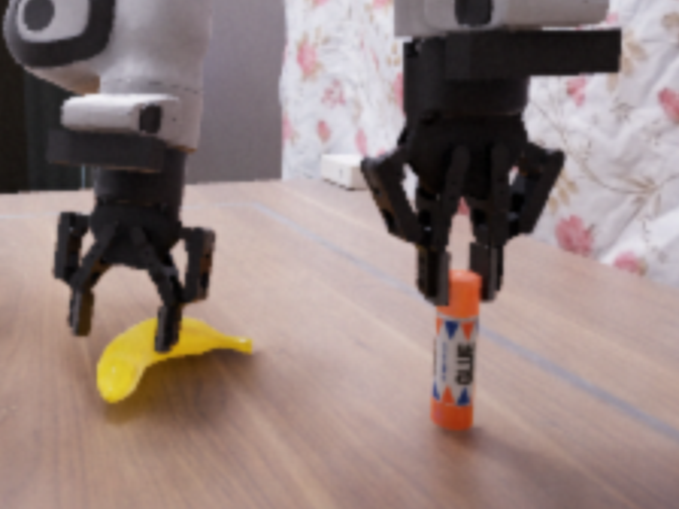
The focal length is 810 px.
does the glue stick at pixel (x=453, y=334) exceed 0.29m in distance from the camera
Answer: Yes
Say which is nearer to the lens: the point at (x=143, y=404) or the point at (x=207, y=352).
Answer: The point at (x=143, y=404)
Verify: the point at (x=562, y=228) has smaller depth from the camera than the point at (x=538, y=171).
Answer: No
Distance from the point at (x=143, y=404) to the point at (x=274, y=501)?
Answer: Roughly 0.153m
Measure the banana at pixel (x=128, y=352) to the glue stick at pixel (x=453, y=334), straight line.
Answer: Roughly 0.237m
